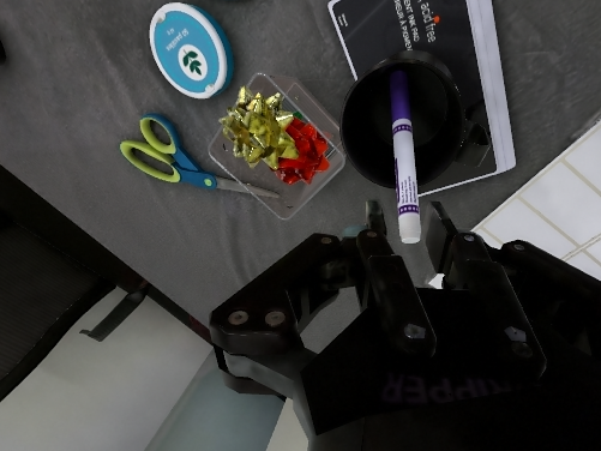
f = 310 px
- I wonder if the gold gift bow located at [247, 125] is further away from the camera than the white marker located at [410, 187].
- Yes.
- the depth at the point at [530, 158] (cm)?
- Approximately 28.1 cm.
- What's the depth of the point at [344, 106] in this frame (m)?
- Approximately 0.210 m.
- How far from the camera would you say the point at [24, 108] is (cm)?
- Approximately 49.0 cm.
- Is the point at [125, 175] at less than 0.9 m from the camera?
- Yes.
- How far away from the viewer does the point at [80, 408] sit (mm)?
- Approximately 1415 mm.
